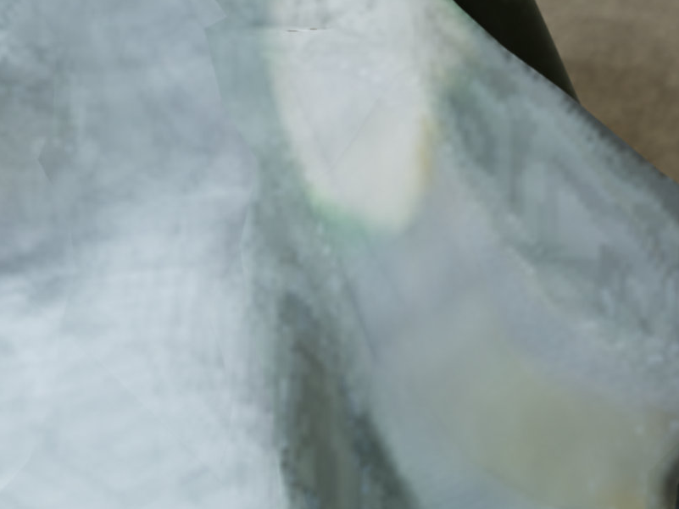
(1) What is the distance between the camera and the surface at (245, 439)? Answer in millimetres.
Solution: Looks like 649 mm.
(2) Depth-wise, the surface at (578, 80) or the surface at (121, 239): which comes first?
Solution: The nearer one is the surface at (121, 239).
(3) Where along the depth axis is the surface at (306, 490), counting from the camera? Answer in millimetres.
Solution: 662 mm from the camera.
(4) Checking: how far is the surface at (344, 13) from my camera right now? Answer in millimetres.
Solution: Depth: 727 mm.
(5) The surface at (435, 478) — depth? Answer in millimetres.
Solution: Close to 702 mm.
